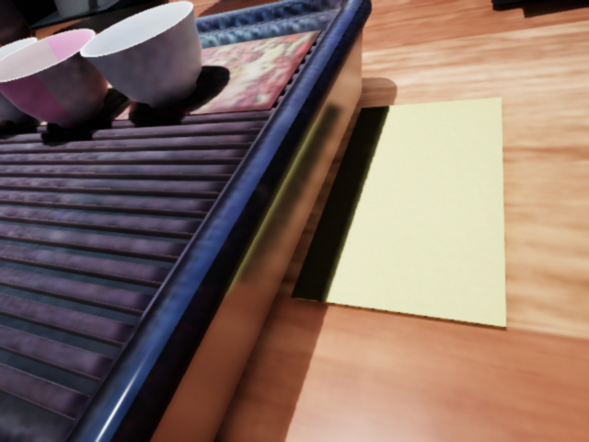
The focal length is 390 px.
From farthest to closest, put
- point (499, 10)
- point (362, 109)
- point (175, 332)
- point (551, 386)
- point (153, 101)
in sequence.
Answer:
point (499, 10) > point (362, 109) > point (153, 101) > point (551, 386) > point (175, 332)

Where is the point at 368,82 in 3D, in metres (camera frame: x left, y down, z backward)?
(-0.048, -0.090, -0.253)

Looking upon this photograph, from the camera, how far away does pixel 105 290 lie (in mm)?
115

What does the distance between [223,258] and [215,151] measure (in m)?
0.066

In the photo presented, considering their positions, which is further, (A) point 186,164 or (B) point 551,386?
(A) point 186,164

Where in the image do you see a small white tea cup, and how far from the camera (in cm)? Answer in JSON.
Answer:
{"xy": [159, 41], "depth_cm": 16.5}

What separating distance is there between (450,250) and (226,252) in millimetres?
87

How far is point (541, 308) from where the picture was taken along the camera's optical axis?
123 millimetres

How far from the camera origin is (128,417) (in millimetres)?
75

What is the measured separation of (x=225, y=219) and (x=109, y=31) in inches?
5.96

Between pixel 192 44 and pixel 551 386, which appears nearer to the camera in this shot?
pixel 551 386

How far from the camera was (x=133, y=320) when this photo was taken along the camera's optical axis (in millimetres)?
109

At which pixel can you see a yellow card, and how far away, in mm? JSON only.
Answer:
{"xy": [389, 243], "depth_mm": 154}

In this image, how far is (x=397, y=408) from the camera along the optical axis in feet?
0.376

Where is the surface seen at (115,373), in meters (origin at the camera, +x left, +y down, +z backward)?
(0.037, 0.032, -0.081)

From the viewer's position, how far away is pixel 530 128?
0.593ft

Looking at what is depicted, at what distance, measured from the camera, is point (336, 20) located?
185mm

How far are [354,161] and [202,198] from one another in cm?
8.7

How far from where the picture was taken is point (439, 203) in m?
0.162
